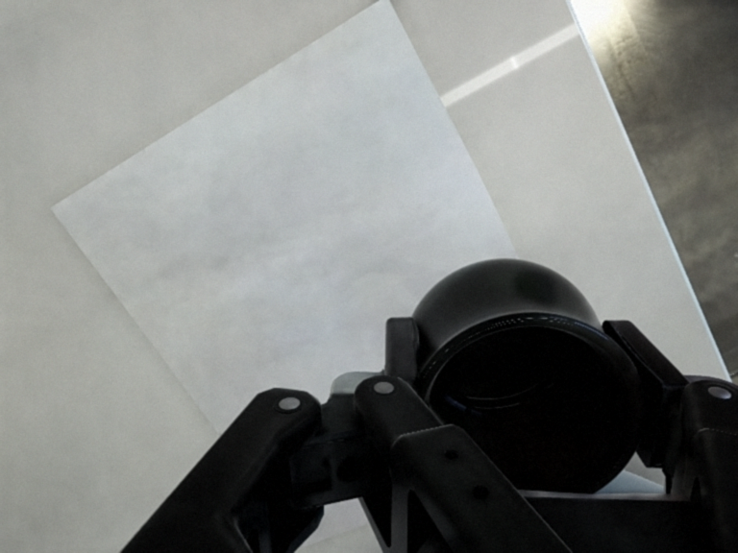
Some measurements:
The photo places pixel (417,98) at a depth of twenty-six centimetres.
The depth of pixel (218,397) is thirty centimetres.
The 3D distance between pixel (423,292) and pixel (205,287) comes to ten centimetres.
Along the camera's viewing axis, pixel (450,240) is twenty-seven centimetres out.
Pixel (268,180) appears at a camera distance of twenty-seven centimetres.
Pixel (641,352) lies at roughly fourteen centimetres from the camera.
